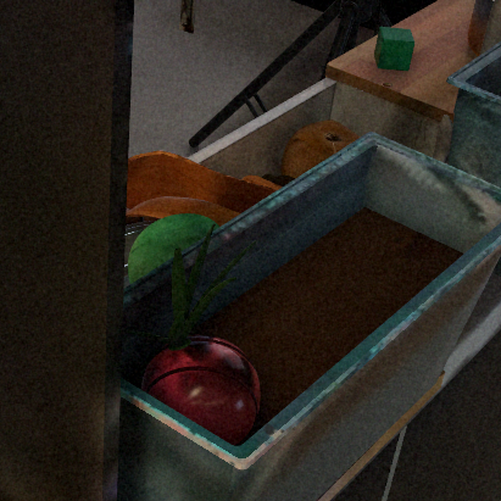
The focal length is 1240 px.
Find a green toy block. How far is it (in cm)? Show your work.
Location: (401, 39)
Endpoints: (392, 69), (396, 28)
Apparent size = √((396 − 392)² + (69 − 28)²) = 41 px
Real size ≈ 3.8 cm
Depth = focal length × real size / apparent size = 1240 × 3.8 / 41 = 114.9 cm
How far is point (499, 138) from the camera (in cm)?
73.6
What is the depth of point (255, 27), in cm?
260.4
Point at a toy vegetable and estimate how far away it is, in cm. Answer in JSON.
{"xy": [220, 379], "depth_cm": 49.9}
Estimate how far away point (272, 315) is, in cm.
58.9
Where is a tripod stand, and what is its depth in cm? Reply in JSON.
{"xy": [351, 14], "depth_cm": 170.5}
